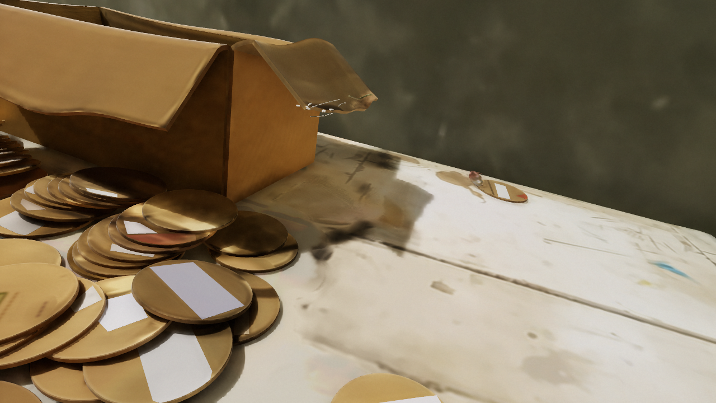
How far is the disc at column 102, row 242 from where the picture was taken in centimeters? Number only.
21.8

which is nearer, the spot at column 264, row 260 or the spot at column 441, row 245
spot at column 264, row 260

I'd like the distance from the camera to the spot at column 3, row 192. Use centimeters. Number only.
25.3

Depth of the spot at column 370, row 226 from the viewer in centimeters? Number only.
31.2

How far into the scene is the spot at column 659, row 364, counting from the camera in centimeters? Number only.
23.0

